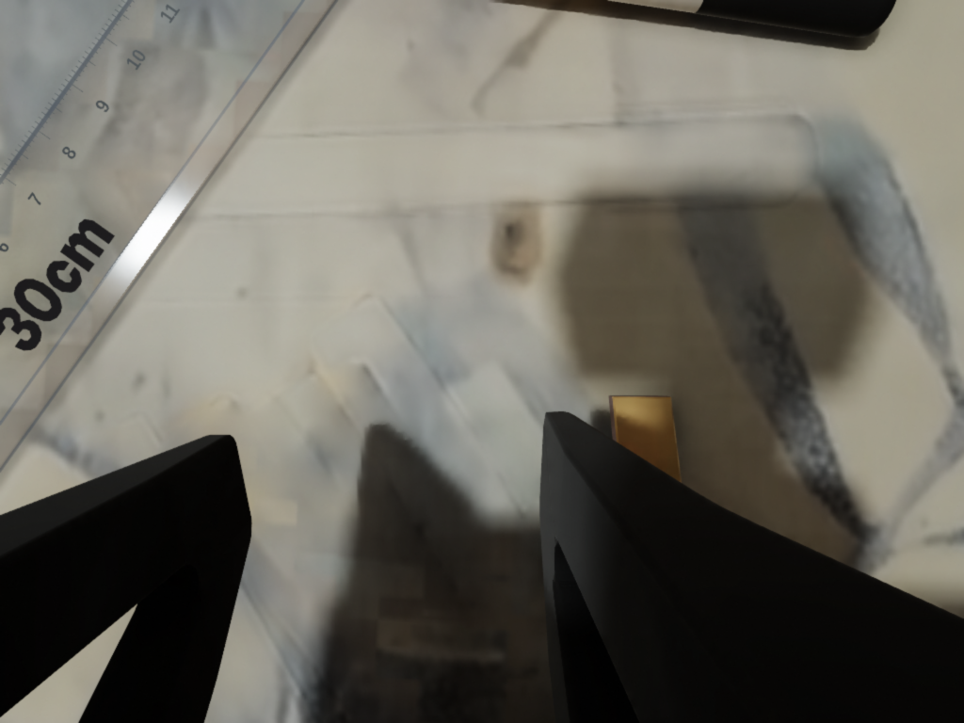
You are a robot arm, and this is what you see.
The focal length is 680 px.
- the spot at pixel 650,442 left or right of hand: Right.
- claw tip to the spot at pixel 72,152 distance: 88 mm.
- fingers to the spot at pixel 632,411 forward along the tool axis: 33 mm.
- TCP lateral offset to the spot at pixel 632,411: Right by 36 mm.
